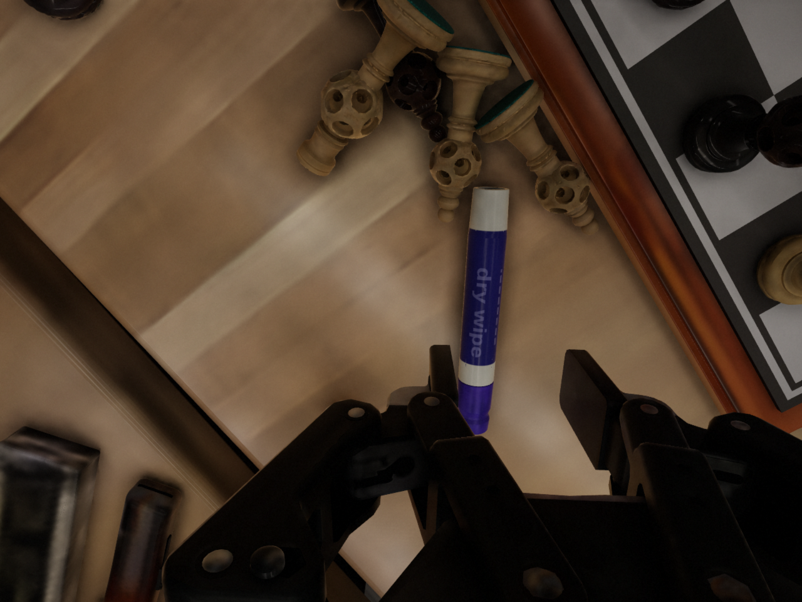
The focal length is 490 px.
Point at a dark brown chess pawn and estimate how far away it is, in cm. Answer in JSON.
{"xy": [420, 89], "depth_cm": 18.6}
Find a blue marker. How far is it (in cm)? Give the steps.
Location: (480, 256)
Opposite edges: (476, 386), (490, 186)
Span in the image = sqrt((490 - 476)^2 + (386 - 186)^2) = 200 px
Real span ≈ 9.1 cm
Depth = focal length * real span / span in the image = 490 * 9.1 / 200 = 22.3 cm
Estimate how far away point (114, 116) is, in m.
0.21
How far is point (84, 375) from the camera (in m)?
0.26
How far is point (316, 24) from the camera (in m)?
0.20
